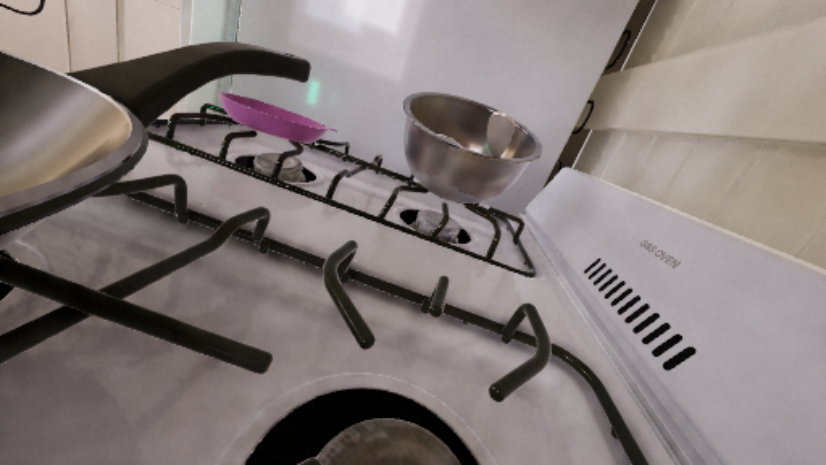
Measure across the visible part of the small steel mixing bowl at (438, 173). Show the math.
True size ≈ 14.0 cm
Opposite edges: (405, 131), (522, 171)
Size in pixels = √((522 − 405)² + (171 − 131)²) = 124 px
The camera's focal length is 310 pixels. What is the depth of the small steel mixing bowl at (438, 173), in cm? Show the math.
Distance = focal length × true size ÷ size in pixels = 310 × 14.0 ÷ 124 = 35.0 cm
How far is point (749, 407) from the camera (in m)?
0.141
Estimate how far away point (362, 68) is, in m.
0.572
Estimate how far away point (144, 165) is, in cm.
25.4
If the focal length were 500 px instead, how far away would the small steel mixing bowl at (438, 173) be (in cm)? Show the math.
Distance = focal length × true size ÷ size in pixels = 500 × 14.0 ÷ 124 = 56.5 cm
